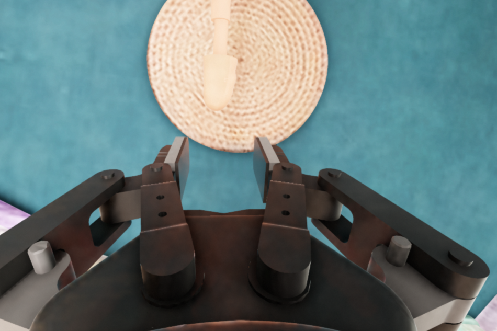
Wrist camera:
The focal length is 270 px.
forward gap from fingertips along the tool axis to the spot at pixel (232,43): 11 cm
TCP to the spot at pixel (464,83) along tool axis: 11 cm
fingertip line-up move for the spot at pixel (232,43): 1 cm right, then 6 cm up
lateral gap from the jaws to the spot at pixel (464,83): 23 cm right
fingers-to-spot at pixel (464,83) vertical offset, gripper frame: 2 cm up
